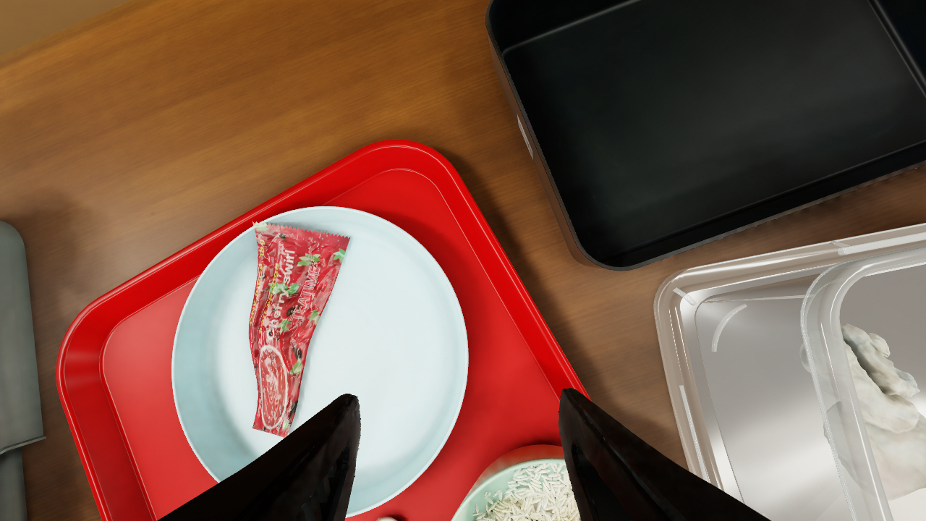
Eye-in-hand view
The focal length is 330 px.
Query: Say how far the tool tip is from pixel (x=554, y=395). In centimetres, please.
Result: 14.0 centimetres
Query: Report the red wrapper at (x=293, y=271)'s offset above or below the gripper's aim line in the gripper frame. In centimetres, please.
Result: down 1.2 centimetres
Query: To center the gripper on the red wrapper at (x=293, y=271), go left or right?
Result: left
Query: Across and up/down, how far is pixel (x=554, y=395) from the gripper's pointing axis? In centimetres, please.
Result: right 6.1 centimetres, then down 8.3 centimetres
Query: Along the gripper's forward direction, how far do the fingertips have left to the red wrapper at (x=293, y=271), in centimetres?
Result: 13.2 centimetres
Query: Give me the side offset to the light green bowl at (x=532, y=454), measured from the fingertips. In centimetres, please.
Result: right 3.9 centimetres
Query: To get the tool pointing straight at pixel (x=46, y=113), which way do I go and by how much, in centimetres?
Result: left 33.0 centimetres, then up 8.7 centimetres
